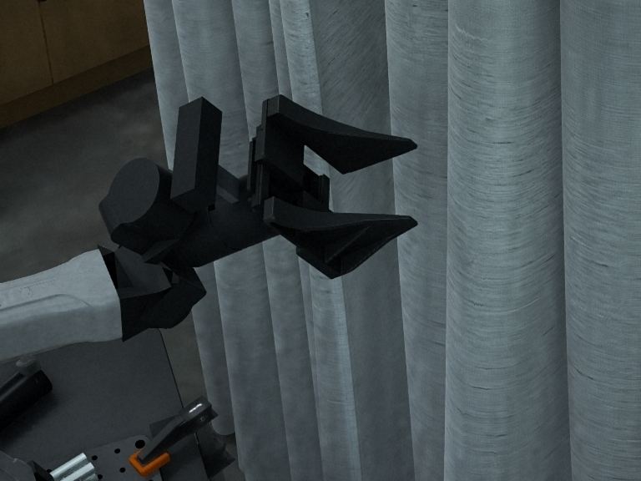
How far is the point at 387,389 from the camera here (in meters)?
2.177

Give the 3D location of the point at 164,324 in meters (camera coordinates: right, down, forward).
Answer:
(-0.134, 0.072, 1.446)

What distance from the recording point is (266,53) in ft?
5.922

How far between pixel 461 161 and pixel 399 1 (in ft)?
0.565

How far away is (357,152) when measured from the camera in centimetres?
140.7

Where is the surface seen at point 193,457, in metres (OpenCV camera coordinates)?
(-0.137, 0.233, 1.823)

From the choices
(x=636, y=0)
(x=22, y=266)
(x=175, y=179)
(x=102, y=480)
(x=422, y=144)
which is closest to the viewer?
(x=636, y=0)

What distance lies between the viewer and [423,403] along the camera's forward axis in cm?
192.1

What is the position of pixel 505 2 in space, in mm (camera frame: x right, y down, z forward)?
(133, -171, 1215)

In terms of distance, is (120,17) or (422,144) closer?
(422,144)

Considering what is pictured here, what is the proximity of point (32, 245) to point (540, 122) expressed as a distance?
190.6 centimetres

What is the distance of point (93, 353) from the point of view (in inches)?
76.05

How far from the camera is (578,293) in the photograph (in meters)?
1.366

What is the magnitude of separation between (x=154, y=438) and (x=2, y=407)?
0.179 m

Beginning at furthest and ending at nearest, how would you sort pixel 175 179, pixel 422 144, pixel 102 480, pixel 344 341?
pixel 344 341 > pixel 102 480 > pixel 422 144 > pixel 175 179

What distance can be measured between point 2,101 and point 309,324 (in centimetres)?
126.1

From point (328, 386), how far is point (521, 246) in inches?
25.73

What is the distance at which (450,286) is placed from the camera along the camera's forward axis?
4.929ft

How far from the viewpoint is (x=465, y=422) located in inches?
64.02

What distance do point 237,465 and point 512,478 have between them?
1.112 meters

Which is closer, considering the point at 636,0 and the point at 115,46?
the point at 636,0

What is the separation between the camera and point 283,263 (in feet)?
6.778

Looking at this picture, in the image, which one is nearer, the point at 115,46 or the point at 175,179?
the point at 175,179
